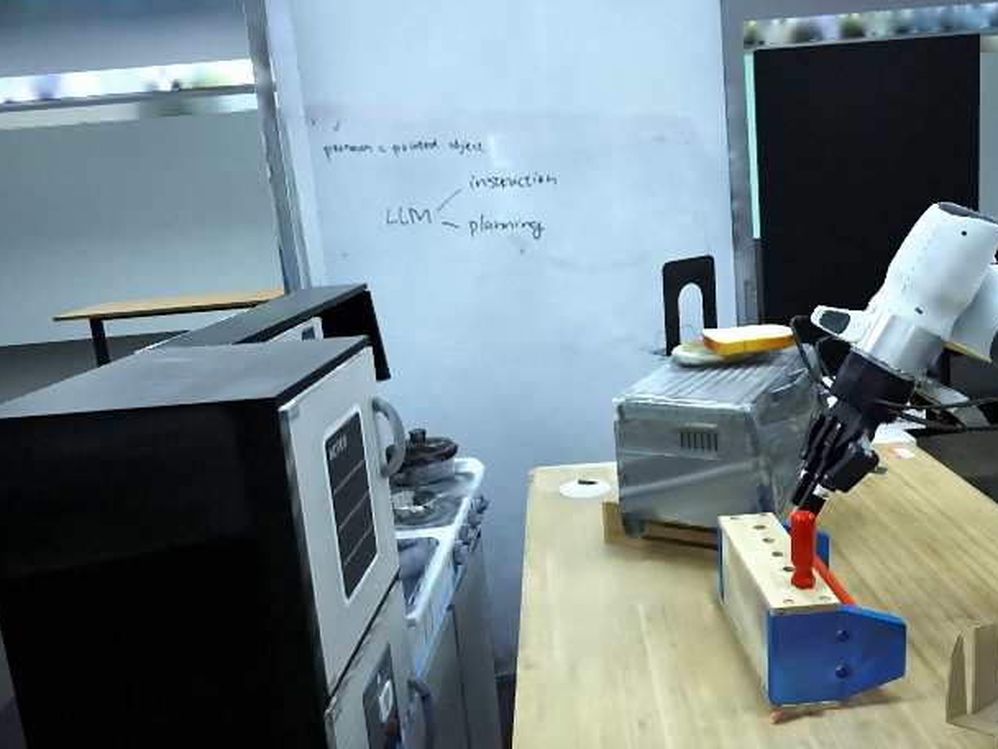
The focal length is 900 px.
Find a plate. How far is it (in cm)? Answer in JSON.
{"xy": [705, 357], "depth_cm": 137.3}
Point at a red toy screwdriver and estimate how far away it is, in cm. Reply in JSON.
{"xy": [800, 528], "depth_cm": 91.8}
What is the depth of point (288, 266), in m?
1.958
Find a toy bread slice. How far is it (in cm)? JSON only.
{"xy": [723, 345], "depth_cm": 136.6}
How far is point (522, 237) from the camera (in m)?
2.069
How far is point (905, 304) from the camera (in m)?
0.902
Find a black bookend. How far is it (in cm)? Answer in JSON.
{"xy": [693, 273], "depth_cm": 149.8}
